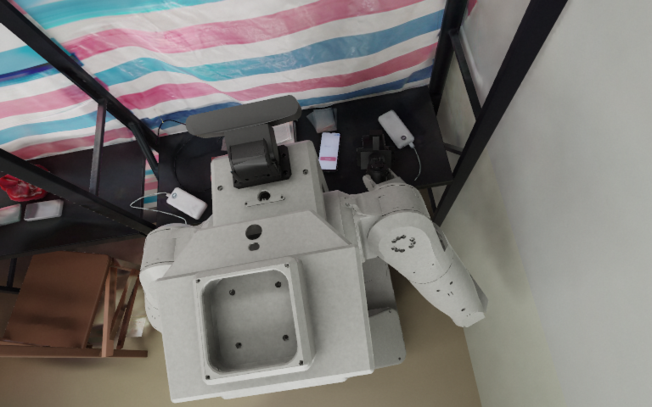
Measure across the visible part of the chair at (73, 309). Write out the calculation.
Physical span ≈ 46.4 cm
Opposite edges: (73, 250), (73, 357)
Span in the image = 357 - 250 = 107 px
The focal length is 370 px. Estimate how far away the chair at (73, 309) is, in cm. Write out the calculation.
Distance = focal length * physical span / span in the image = 370 * 46.4 / 107 = 160.4 cm
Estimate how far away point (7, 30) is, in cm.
97.3
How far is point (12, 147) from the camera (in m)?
1.451
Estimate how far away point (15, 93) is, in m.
1.164
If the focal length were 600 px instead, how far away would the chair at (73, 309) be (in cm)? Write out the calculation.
Distance = focal length * physical span / span in the image = 600 * 46.4 / 107 = 260.2 cm
